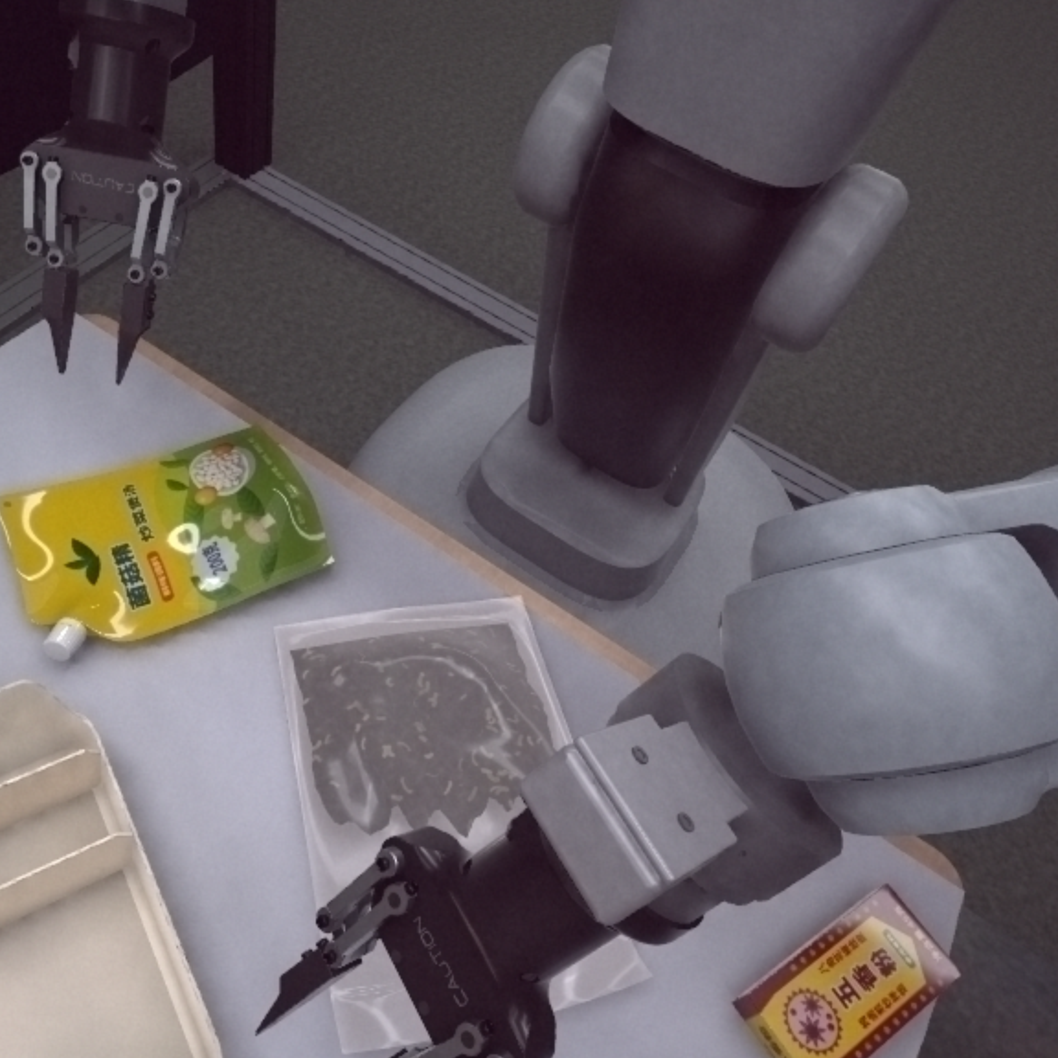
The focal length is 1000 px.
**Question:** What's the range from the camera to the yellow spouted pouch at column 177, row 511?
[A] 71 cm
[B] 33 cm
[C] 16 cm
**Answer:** [A] 71 cm

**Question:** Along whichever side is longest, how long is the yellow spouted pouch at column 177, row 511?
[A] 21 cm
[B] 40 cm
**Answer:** [A] 21 cm

